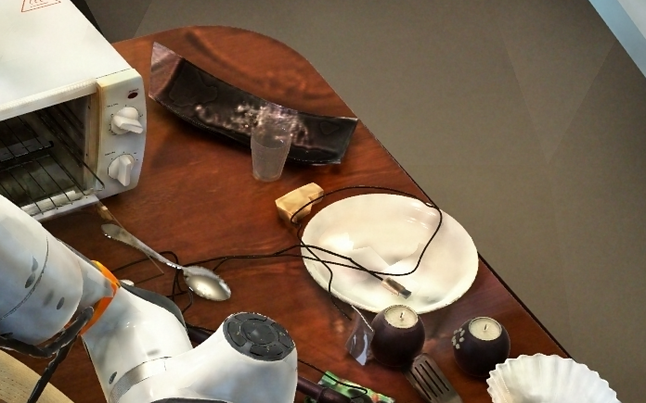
Need depth of the flowered candle holder at (x=479, y=340) from the camera. Measure in meters. No need to be exact.
Answer:
2.5 m
Need depth of the notched tan block at (x=313, y=190) from the camera. Measure in meters. No need to be exact.
Answer:
2.8 m
Need depth of the dark candle holder at (x=393, y=338) from the camera. Measure in meters. No need to be exact.
Answer:
2.5 m
Need depth of the spoon at (x=199, y=281) from the camera. Measure in meters. No need to be exact.
Answer:
2.6 m
Need depth of the clear cup at (x=268, y=167) from the camera. Measure in meters. No need to be exact.
Answer:
2.8 m
Need depth of the spot at pixel (x=547, y=219) from the camera. Measure in meters. No need to be exact.
Answer:
4.0 m
What's the z-distance of the spot at pixel (x=71, y=288) from the camera? Measure in meters. No need to be exact.
Answer:
1.9 m
Please give distance of the clear cup at (x=268, y=167) from the spot at pixel (x=547, y=219). Measure in meters. No need to be exact.
Answer:
1.4 m
